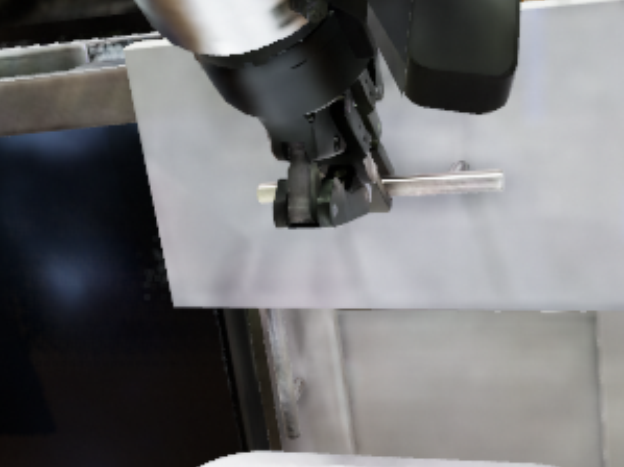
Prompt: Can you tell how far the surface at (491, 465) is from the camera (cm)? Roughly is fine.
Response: The camera is 64 cm from the surface at (491, 465).

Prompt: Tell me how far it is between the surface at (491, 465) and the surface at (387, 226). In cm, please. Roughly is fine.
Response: It's about 17 cm.

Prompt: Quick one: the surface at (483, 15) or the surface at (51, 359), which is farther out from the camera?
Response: That would be the surface at (51, 359).

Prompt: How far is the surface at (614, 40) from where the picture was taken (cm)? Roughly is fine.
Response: 51 cm or so.

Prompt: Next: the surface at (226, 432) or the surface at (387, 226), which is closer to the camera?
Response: The nearer one is the surface at (387, 226).

